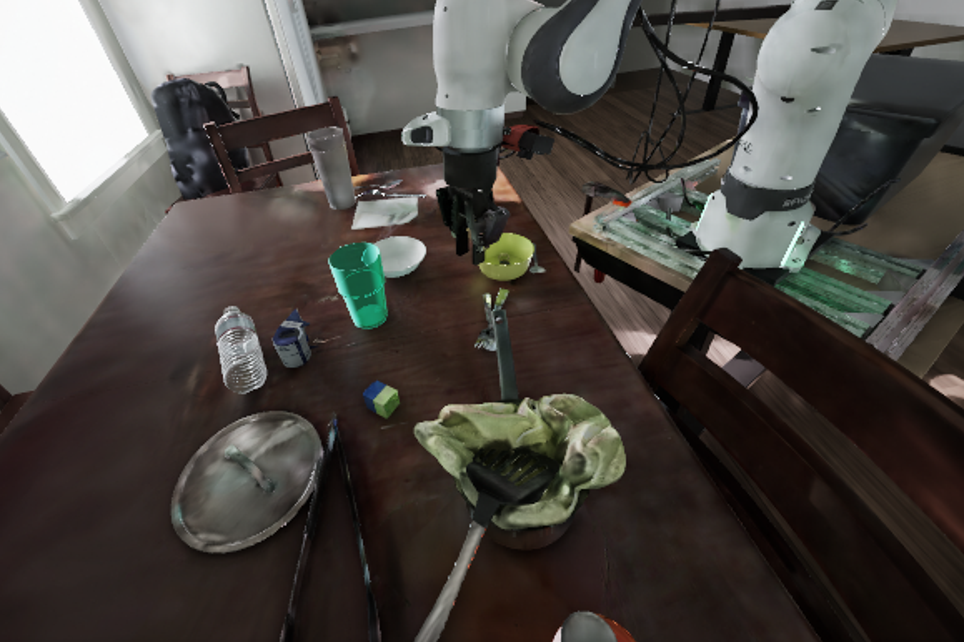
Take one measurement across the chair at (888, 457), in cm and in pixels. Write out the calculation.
Physical span: about 20.5 cm
Edge pixels: (814, 557), (938, 391)
Span in the image = sqrt((938 - 814)^2 + (557 - 391)^2) = 207 px
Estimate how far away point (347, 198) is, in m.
1.160
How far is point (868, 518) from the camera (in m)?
0.413
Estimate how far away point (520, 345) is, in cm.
71.6
